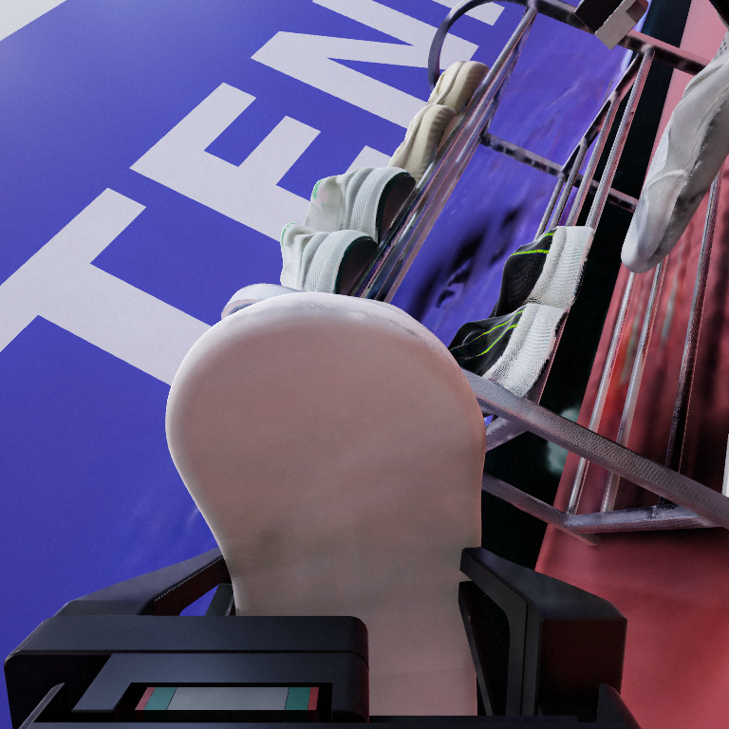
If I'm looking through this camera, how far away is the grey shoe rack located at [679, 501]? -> 0.306 metres
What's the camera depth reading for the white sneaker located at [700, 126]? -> 0.339 metres
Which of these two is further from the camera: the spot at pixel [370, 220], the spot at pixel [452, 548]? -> the spot at pixel [370, 220]
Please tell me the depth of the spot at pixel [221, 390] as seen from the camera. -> 0.094 metres
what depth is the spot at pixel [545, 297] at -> 0.345 metres
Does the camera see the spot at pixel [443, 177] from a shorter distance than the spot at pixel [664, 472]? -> no
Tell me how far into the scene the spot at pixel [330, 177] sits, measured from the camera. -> 0.372 metres
